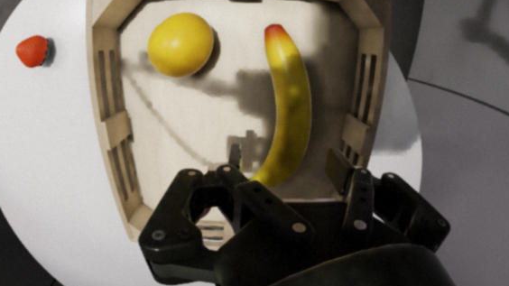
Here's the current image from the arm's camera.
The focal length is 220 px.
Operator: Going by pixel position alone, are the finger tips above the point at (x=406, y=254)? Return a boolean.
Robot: True
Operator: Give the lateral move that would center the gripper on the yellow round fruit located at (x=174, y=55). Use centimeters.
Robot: 8.6 to the left
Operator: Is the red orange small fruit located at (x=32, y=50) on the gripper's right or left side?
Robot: left
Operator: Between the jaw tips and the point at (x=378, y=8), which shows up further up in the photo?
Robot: The point at (x=378, y=8)
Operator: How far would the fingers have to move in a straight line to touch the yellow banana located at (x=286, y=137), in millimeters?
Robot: 39
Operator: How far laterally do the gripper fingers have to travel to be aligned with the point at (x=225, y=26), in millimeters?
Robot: 51 to the left
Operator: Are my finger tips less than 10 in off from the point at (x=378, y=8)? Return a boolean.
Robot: True
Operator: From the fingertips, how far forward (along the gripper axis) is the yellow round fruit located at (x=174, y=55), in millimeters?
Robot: 16
